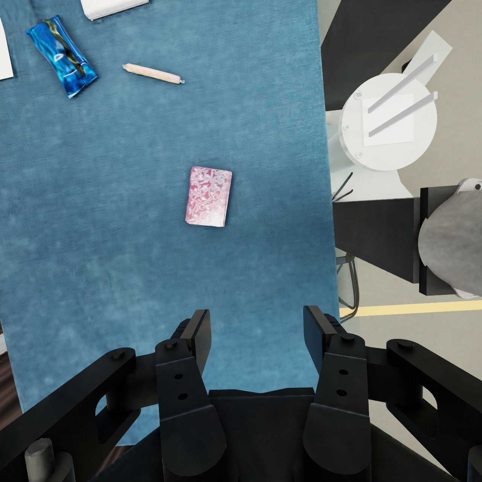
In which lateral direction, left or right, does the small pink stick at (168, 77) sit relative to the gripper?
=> Relative to the gripper, the small pink stick is on the left.
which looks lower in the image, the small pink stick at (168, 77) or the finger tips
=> In the image, the finger tips appear lower than the small pink stick at (168, 77).
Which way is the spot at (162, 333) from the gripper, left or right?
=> To line up with the spot at (162, 333), the gripper must shift left.
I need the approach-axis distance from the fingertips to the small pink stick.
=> Along the tool axis, the small pink stick sits beyond the tool tip by 28.2 cm.
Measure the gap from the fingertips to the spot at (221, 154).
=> From the fingertips, the distance to the spot at (221, 154) comes to 33.6 cm.
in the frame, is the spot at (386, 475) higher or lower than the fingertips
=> The spot at (386, 475) is lower in the frame.
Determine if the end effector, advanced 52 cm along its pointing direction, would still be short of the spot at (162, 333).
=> No.
